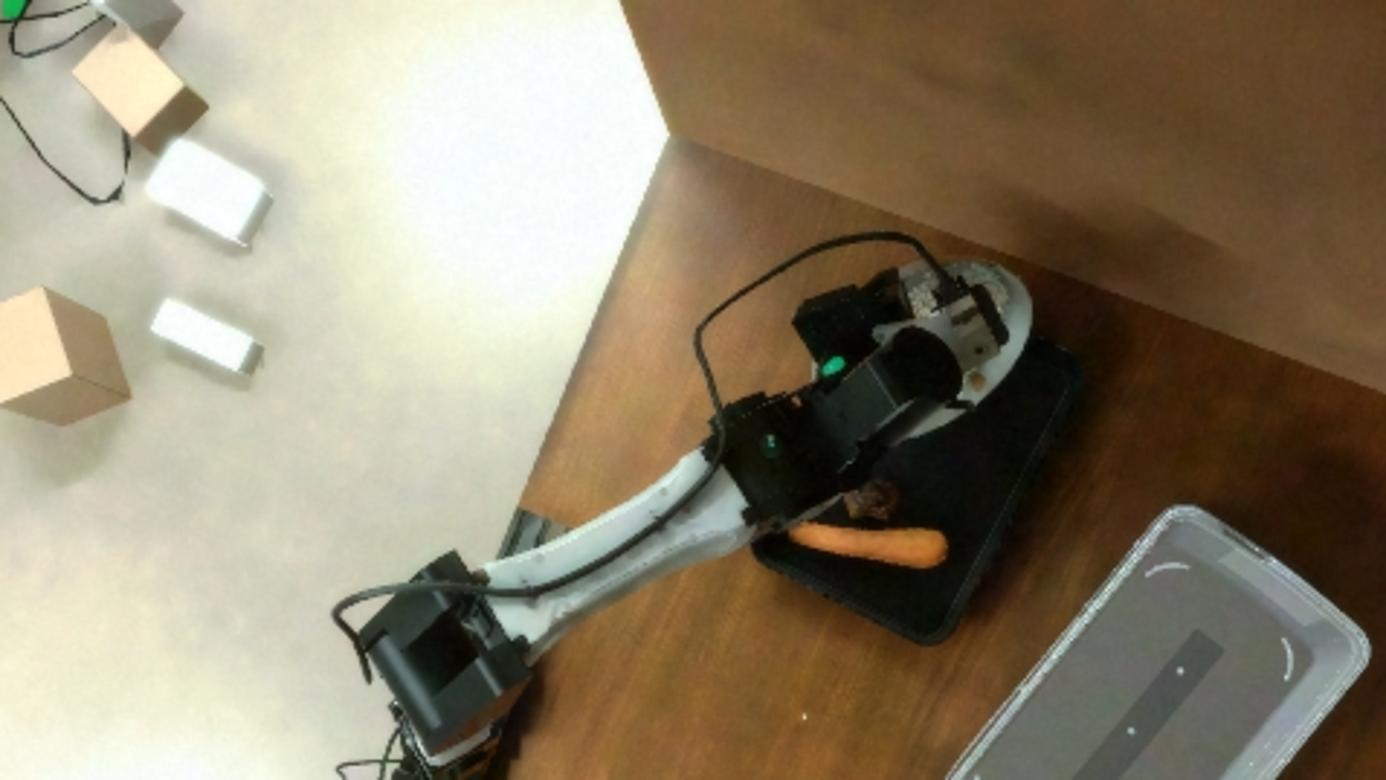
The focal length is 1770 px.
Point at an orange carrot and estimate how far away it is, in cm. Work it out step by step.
Position in the image: (920, 552)
Endpoints: (791, 541), (947, 549)
Apparent span = √((947 - 791)² + (549 - 541)²) = 156 px
True span ≈ 12.8 cm
Depth = focal length × true span / apparent span = 1770 × 12.8 / 156 = 145.2 cm
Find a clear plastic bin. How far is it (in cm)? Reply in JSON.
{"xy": [1190, 743], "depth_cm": 143.2}
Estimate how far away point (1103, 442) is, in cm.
146.2
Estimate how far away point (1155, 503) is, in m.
1.453
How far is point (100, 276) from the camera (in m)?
2.396
